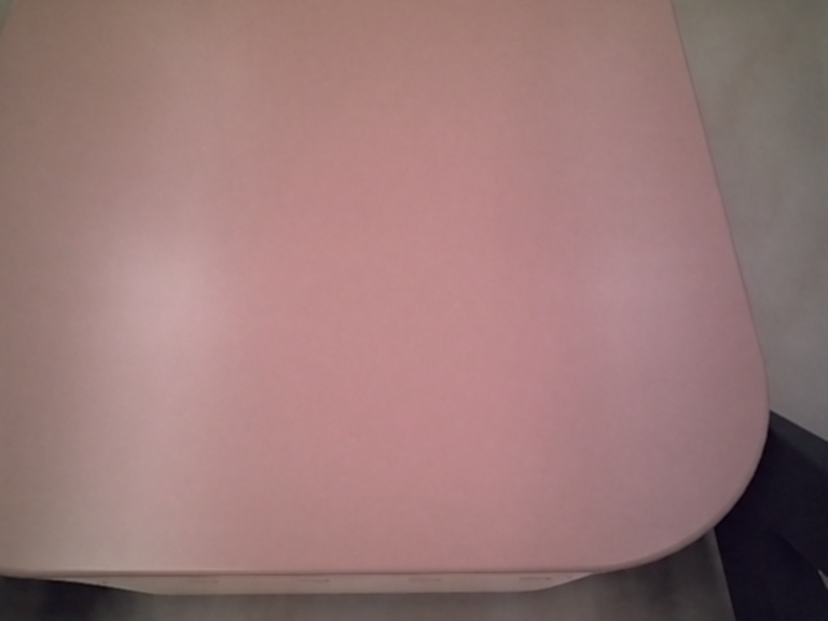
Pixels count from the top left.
The left-right offset of the spot at pixel <809, 353> with respect to the end effector is 67 mm right.
To grasp the spot at pixel <735, 116>, the jaws have to slide right.
Seen from the camera, the spot at pixel <299, 101> lies at a depth of 84 mm.
The arm's lateral step to align the jaws with the spot at pixel <299, 101> is 6 mm left.
Looking down the gripper's axis, the fingertips are behind the spot at pixel <735, 116> by 61 mm.
